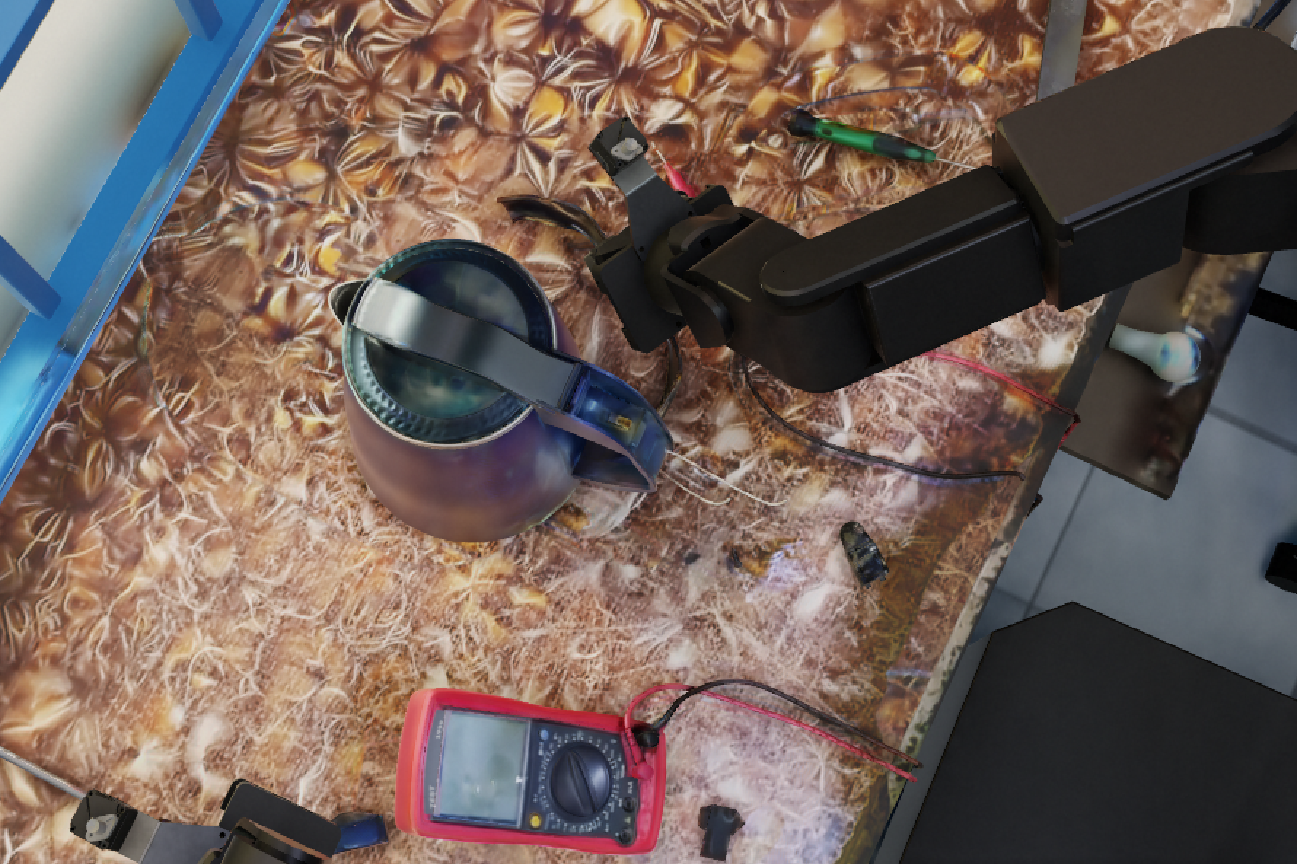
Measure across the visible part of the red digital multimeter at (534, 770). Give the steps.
Physical size: about 8.2 cm
Edges: (530, 844), (539, 705)
Apparent size = sqrt((539 - 530)^2 + (844 - 705)^2) = 139 px
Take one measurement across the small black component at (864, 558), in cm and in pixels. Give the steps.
Physical size: about 4.2 cm
Edges: (846, 521), (875, 579)
Apparent size = sqrt((875 - 846)^2 + (579 - 521)^2) = 65 px
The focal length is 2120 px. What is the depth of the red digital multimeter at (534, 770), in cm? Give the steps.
Distance = focal length * physical size / apparent size = 2120 * 8.2 / 139 = 125.1 cm
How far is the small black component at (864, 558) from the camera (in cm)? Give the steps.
Distance = focal length * physical size / apparent size = 2120 * 4.2 / 65 = 137.0 cm
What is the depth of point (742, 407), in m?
1.404
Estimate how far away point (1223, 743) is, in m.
2.084
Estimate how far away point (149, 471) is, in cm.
140.5
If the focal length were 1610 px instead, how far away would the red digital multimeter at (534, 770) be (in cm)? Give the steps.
Distance = focal length * physical size / apparent size = 1610 * 8.2 / 139 = 95.0 cm
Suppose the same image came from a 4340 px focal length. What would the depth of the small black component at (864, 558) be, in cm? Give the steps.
Distance = focal length * physical size / apparent size = 4340 * 4.2 / 65 = 280.4 cm
